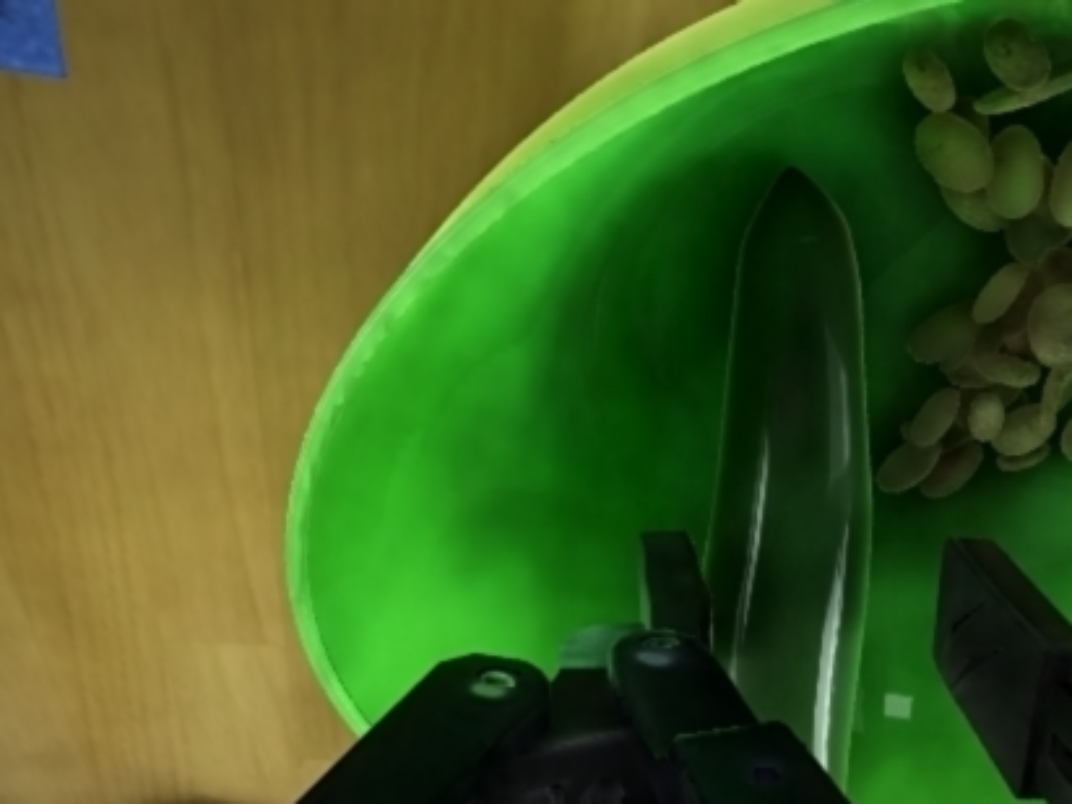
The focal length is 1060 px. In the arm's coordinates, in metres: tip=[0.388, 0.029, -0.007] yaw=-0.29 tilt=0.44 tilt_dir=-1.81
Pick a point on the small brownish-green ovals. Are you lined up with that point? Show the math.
Small brownish-green ovals: pixel (1062, 329)
Going straight down, the gripper lands at: (791, 483)
Gap right in the picture ~ 0.039 m
Gap up in the picture ~ 0.030 m
Picture right, in the arm's axes = (cos(yaw), sin(yaw)) = (cos(-0.29), sin(-0.29)) = (0.958, -0.286)
Picture up, in the arm's axes = (-sin(yaw), cos(yaw)) = (0.286, 0.958)
Move = gap right * picture right + gap up * picture up = 0.039 * (0.958, -0.286) + 0.030 * (0.286, 0.958) = (0.046, 0.018) m
Goal = tip + move = (0.388, 0.029) + (0.046, 0.018) = (0.434, 0.047) m
Distance to move = sqrt(0.046**2 + 0.018**2) = 0.049 m
Lined up (within 0.02 m)? 0.049 >= 0.02, so no
